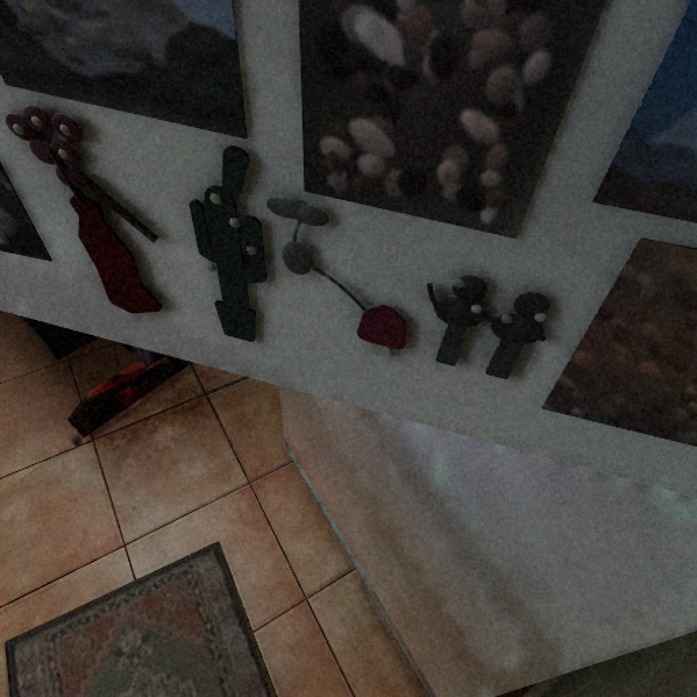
### In the actual world, pixel (384, 155) is how far from pixel (648, 255)? A rough figure will do. Spell it out.
Ten centimetres

### How far into the scene is the dark red decoration at (116, 256), counting from the camera? A rough figure will do. Spell it out.
Twenty-four centimetres

### the depth at the magnet at (458, 319)? A rough figure will do. Spell it out.
Twenty-one centimetres

### Pixel (509, 644) — depth? A rough figure will do. Spell it out.
Sixty-three centimetres

### Which object lies further away from the lens, pixel (648, 255) or pixel (520, 460)?
Pixel (520, 460)

